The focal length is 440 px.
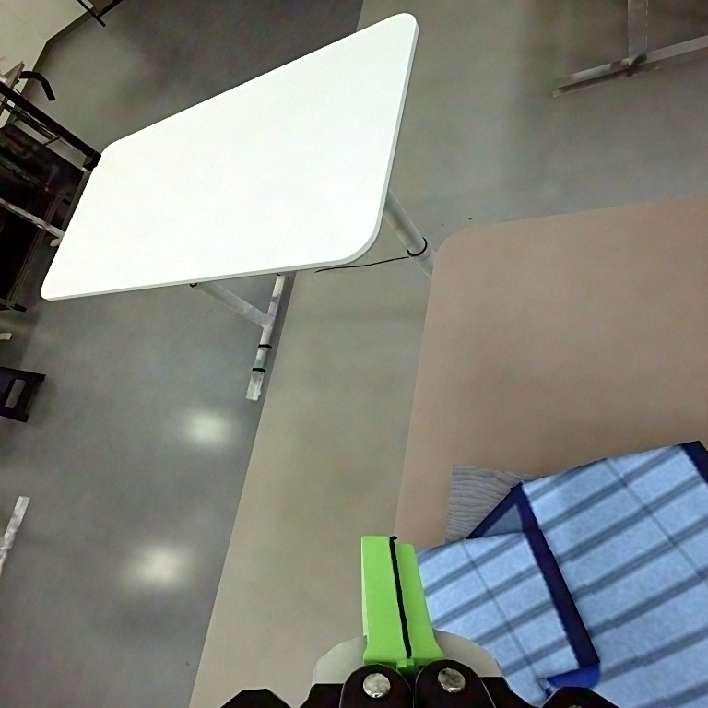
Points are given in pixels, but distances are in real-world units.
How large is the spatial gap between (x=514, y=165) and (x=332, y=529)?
1.54 metres

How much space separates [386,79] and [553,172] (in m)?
1.02

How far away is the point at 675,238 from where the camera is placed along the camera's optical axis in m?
0.50

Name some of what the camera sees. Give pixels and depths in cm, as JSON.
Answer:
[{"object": "board", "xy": [473, 493], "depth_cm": 42.5}]

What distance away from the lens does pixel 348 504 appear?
1.57 metres

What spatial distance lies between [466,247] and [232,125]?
2.580ft

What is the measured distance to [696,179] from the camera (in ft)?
4.45

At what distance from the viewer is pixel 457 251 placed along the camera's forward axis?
2.078 feet

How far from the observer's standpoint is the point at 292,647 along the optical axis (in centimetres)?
149.4

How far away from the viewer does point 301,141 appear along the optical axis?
92.4 cm

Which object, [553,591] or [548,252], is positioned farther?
[548,252]

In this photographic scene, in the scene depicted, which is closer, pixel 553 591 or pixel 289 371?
pixel 553 591

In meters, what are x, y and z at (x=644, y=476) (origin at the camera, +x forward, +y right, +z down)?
(0.361, 0.240, 0.101)

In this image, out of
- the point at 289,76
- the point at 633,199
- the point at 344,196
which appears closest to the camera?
the point at 344,196

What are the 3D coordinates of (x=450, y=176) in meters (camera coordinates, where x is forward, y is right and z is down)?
(1.840, 0.405, -0.747)

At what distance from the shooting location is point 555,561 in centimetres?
36.7

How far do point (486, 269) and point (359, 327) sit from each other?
1.22 metres

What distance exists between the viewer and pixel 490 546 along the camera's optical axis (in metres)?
0.39
